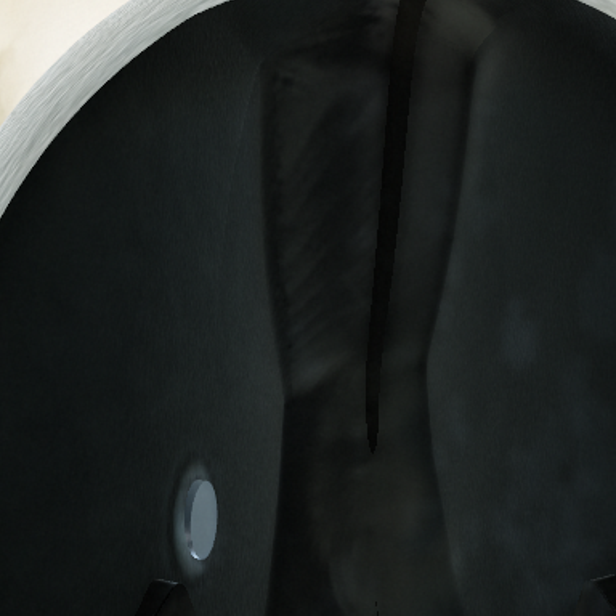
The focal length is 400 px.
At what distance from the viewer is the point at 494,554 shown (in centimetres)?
10.9

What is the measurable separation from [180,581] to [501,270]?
0.15 meters

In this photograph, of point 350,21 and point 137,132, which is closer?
point 137,132

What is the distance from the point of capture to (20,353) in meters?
0.04

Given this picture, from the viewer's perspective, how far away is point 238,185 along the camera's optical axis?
131 millimetres

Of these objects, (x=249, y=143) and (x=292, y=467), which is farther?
(x=292, y=467)

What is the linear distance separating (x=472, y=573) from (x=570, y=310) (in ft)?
0.37

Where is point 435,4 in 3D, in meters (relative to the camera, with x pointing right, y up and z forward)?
(0.044, 0.123, 0.122)

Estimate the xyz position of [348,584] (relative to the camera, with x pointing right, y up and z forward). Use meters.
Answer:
(0.015, -0.141, 0.170)

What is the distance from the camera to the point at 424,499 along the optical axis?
0.21 metres

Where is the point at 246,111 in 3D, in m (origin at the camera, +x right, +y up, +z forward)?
(-0.024, 0.068, 0.127)

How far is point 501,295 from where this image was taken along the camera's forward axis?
14.1 cm

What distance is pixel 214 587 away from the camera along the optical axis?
0.09 metres

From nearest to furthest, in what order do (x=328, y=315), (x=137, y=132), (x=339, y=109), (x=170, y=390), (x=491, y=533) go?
(x=137, y=132) < (x=170, y=390) < (x=491, y=533) < (x=339, y=109) < (x=328, y=315)

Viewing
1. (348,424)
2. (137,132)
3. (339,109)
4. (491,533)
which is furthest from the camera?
(348,424)

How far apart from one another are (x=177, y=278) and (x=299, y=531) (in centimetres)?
17.0

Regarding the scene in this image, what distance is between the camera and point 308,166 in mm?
167

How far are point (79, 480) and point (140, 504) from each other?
2.1 centimetres

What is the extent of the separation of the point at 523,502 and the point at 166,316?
0.11 m

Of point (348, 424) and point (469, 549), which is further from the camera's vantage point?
point (348, 424)

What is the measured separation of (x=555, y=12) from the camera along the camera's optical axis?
0.07 meters

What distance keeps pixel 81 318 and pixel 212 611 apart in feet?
0.29

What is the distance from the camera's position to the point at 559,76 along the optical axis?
0.274 feet
